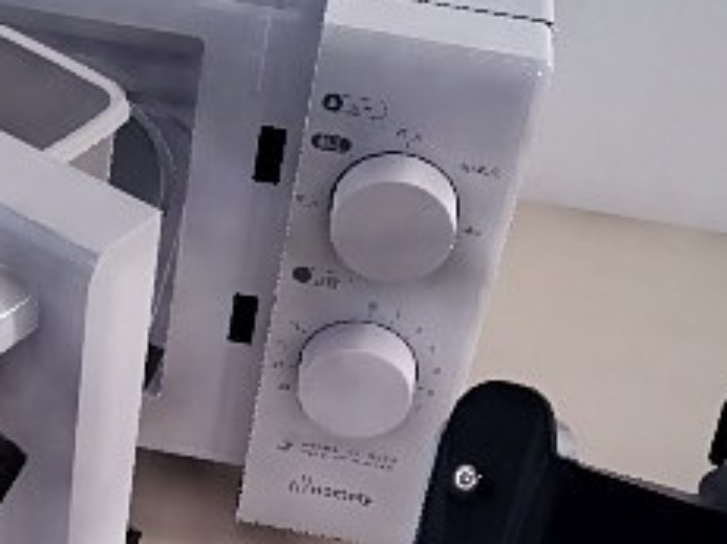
I'm wondering how far the surface at 196,300 is from the surface at 703,532. -> 35.1 centimetres
What's the distance from my viewpoint to the surface at 467,146? -> 55.3 centimetres
Depth reading at the surface at 612,438? -> 78.5 centimetres
Can you tell how far the surface at 643,281 is from the camera? -> 90.4 centimetres
Estimate the true distance between the surface at 218,117 and the surface at 643,281. -> 38.6 centimetres
What distance is the surface at 703,532 from the camera at? -> 31.5 centimetres
Can you tell how far the surface at 196,300 is from the camera? -> 63.7 centimetres
the depth at the surface at 382,99? -> 54.4 centimetres
